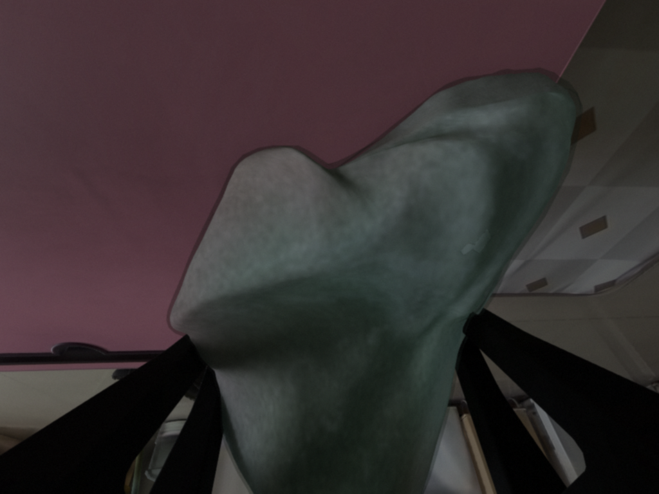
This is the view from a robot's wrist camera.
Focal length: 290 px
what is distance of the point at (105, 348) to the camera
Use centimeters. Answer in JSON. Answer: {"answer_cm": 26.1}
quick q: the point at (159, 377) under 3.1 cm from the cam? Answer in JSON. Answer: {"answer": false}
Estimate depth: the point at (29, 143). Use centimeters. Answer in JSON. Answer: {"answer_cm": 12.1}
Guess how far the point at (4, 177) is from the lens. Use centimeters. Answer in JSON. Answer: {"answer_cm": 13.1}
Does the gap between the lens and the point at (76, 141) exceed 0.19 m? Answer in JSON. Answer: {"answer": false}
